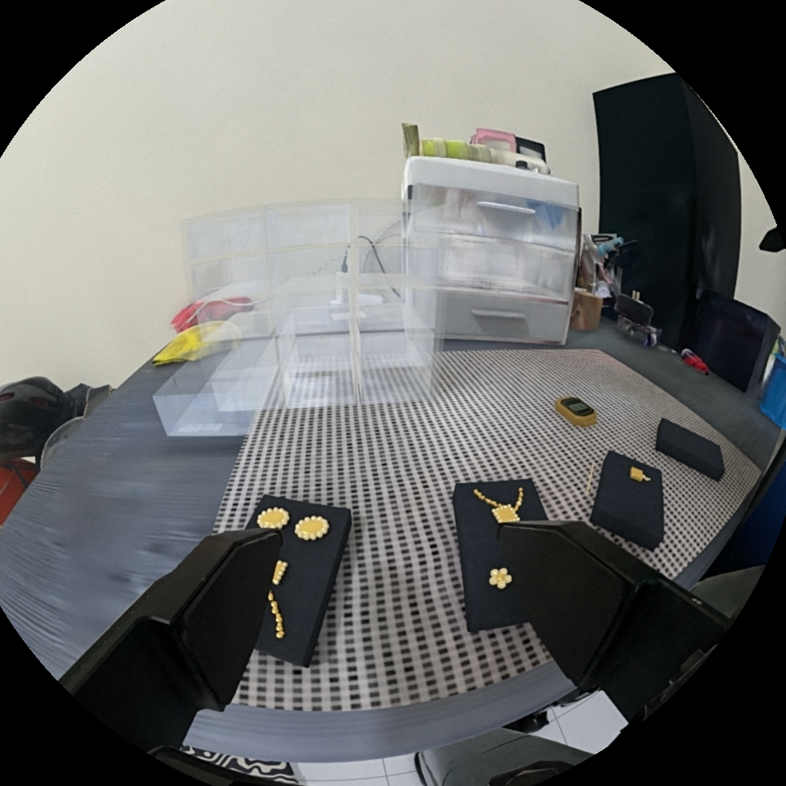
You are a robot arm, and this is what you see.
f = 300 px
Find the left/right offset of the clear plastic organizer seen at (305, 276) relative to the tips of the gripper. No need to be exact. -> It's 5cm left.
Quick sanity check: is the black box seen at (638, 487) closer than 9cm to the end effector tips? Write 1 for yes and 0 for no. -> 0
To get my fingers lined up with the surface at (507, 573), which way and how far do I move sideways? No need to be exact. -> Close to 5cm right.
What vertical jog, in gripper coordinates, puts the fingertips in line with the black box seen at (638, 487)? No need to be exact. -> It's 2cm down in the gripper's frame.
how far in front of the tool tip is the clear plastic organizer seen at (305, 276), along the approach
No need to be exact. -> Approx. 11cm.
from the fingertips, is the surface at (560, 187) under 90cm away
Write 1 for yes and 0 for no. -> 1
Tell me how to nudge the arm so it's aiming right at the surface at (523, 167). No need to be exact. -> The offset is 19cm right and 32cm up.
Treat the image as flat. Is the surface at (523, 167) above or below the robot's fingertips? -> In the image, the surface at (523, 167) is above the robot's fingertips.
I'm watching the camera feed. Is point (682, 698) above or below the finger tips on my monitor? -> In the picture, point (682, 698) is below the finger tips.
